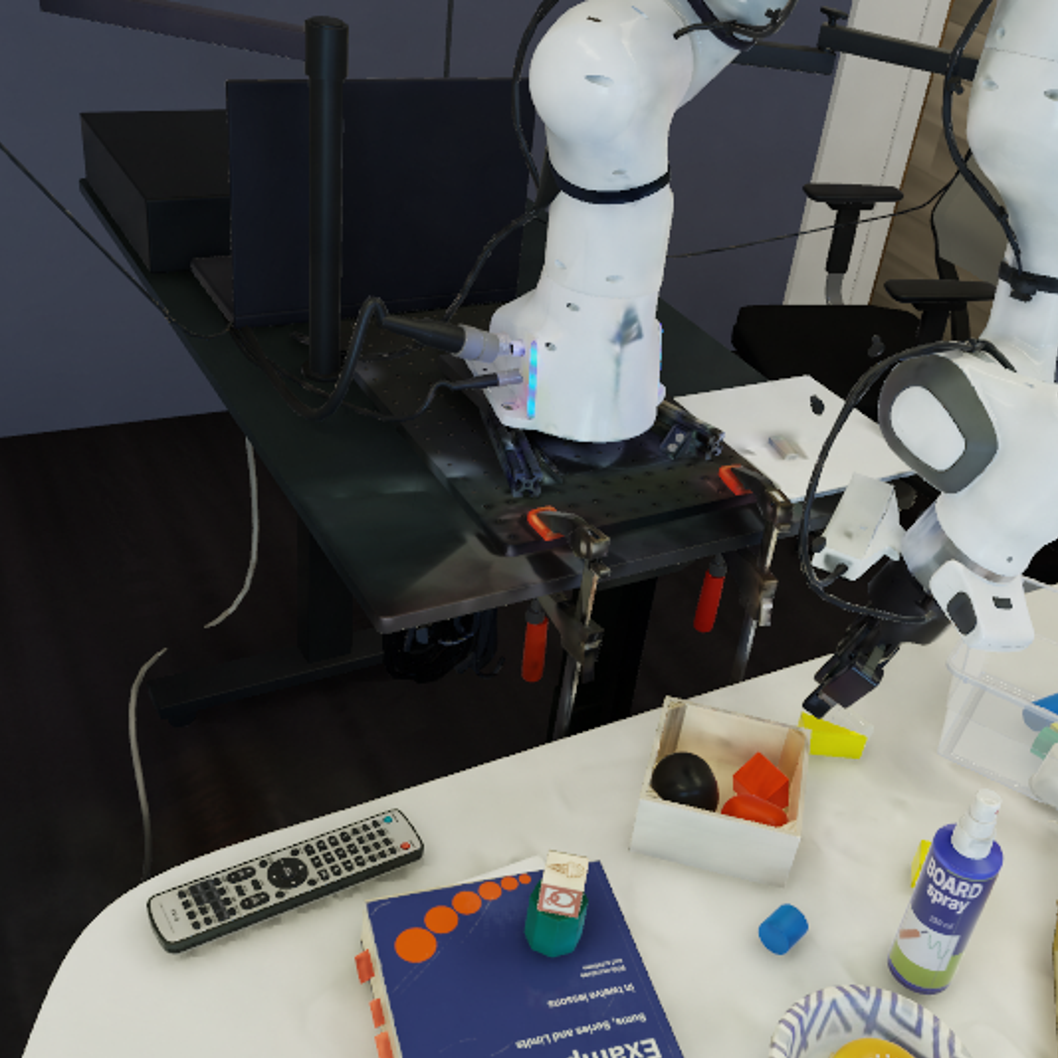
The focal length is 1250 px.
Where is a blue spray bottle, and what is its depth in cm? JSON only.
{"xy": [928, 950], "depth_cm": 92.5}
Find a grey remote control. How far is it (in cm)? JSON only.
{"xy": [349, 848], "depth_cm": 96.7}
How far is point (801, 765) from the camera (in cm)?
106.6
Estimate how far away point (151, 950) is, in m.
0.897
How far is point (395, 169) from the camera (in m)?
1.359
